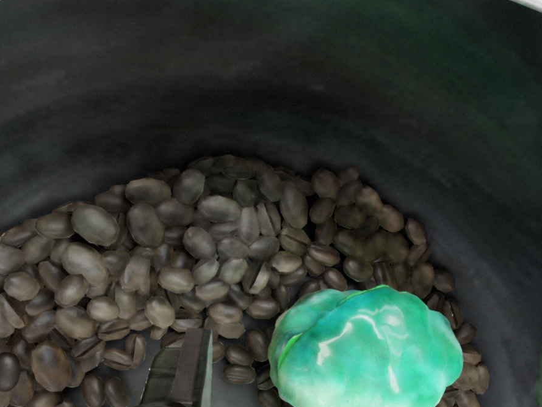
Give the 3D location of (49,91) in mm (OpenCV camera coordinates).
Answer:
(-49, -25, 129)

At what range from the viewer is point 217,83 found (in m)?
0.159

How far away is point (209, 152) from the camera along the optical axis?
0.182 meters

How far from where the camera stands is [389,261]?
0.637 feet

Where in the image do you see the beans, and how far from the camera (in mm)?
[249,267], 180 mm

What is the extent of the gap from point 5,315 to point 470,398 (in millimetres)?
152

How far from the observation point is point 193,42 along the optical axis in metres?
0.119

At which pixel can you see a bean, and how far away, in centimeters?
[5, 363], 15.7 centimeters

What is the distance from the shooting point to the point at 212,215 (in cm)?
17.6

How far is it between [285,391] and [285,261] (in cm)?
4.4

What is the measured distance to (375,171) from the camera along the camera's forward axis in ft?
0.621

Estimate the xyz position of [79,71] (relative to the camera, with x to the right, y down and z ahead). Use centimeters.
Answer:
(-3.9, -2.7, 12.1)

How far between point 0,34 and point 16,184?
3.49 inches

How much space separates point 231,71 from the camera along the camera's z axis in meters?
0.148

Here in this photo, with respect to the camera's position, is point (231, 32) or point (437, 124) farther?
point (437, 124)

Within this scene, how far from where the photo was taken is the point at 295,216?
0.605 ft

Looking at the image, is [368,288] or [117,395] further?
[368,288]

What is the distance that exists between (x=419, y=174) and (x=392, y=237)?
23mm

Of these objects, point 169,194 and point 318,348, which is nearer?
point 318,348
